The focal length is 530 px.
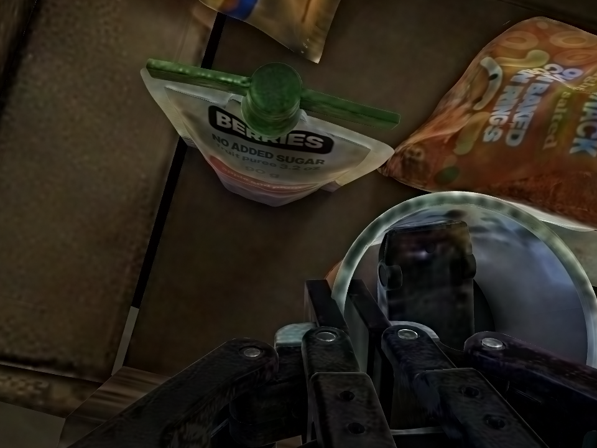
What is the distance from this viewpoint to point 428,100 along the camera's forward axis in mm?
275

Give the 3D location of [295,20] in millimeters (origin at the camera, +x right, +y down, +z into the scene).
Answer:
(-1, -92, 238)

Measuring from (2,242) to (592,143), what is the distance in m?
0.239

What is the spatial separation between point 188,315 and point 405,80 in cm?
16.1

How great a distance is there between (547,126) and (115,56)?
0.189 meters

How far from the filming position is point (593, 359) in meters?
0.157

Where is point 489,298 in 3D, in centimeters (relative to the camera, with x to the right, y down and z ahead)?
(7.8, 3.0, 21.7)

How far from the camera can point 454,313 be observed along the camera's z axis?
7.19 inches

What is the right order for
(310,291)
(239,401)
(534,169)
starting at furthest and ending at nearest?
(534,169) > (310,291) > (239,401)

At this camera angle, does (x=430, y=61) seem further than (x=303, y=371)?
Yes

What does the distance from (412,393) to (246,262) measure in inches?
5.97

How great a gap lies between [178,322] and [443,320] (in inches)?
4.83

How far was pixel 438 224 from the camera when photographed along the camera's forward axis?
176 mm

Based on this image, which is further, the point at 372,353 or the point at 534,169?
the point at 534,169

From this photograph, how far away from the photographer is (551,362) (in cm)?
11.7

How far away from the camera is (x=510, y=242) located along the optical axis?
18.1 cm

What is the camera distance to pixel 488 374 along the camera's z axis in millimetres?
119

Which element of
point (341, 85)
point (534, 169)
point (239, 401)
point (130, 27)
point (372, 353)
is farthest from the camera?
point (341, 85)

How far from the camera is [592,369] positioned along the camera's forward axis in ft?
0.375

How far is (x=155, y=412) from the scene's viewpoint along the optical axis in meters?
0.095

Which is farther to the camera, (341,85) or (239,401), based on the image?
(341,85)

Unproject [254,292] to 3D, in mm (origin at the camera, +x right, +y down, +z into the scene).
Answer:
(-21, 33, 250)

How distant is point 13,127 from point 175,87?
0.105 m
